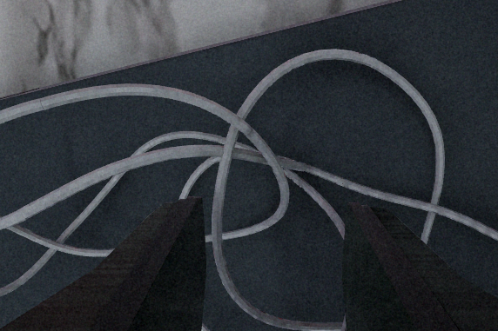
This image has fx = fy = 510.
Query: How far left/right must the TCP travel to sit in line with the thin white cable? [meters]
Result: 0.032 meters to the left
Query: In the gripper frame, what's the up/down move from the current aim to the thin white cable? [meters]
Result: 0.022 meters up
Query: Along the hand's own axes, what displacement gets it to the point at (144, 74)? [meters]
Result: 0.039 meters to the left / 0.038 meters up / 0.065 meters forward
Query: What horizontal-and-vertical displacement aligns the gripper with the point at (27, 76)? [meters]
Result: 0.104 meters to the left / 0.036 meters up
